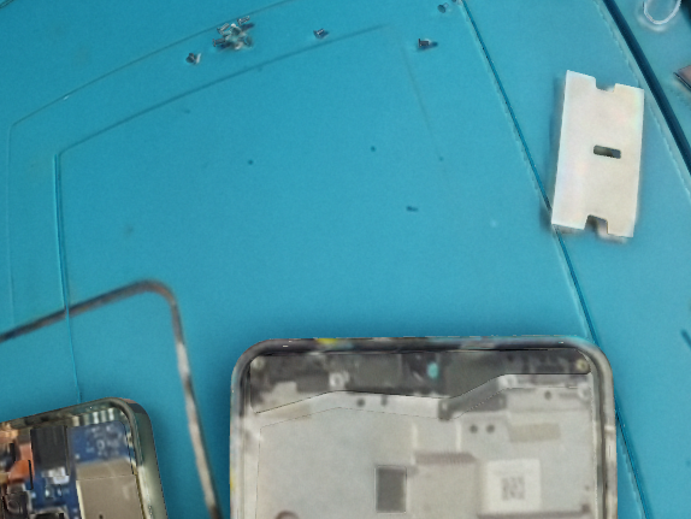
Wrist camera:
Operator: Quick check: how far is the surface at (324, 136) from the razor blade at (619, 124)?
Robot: Looks like 7.0 centimetres.
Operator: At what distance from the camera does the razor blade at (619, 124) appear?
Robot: The depth is 12.5 centimetres.
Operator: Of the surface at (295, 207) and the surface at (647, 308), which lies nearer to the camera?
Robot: I'd say the surface at (647, 308).
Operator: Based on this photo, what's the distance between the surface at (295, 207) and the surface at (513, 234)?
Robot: Somewhere around 5.0 centimetres.
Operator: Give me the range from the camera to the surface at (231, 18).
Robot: Close to 16.1 centimetres.
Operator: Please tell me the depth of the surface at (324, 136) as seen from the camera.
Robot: 14.3 centimetres or so.
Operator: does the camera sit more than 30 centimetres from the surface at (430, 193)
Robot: no
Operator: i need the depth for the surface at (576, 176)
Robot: That's 12.4 centimetres.
